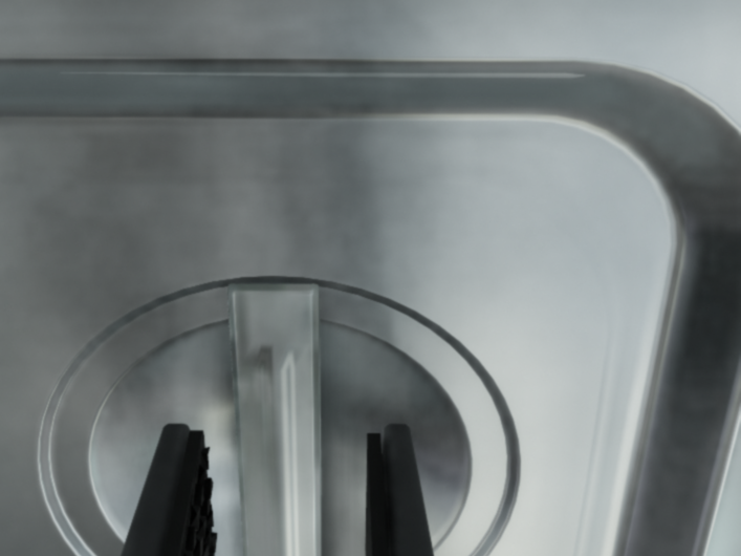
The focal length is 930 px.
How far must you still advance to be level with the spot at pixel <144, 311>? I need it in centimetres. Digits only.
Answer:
0.6
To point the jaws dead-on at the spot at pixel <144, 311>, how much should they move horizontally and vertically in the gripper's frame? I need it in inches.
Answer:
0.8 left and 1.2 up
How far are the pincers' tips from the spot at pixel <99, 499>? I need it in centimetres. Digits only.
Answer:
3.4
